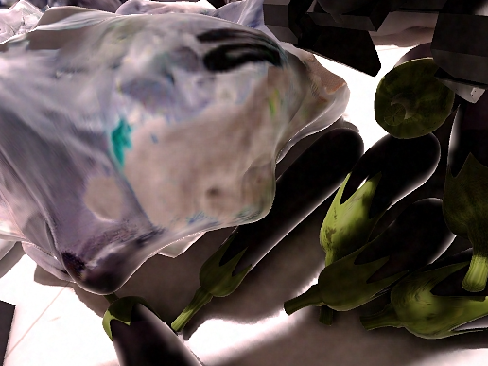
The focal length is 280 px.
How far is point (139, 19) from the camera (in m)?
0.170
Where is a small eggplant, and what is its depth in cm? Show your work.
Pixel: (351, 273)
Edges: (358, 248), (389, 290)
Size in the image = √((389 − 358)² + (290 − 248)²) = 52 px
Actual size ≈ 4.0 cm
Depth = focal length × actual size ÷ size in the image = 280 × 4.0 ÷ 52 = 21.5 cm
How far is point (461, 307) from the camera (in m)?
0.179
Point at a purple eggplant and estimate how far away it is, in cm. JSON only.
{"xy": [483, 210], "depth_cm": 18.4}
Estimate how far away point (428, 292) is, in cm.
19.0
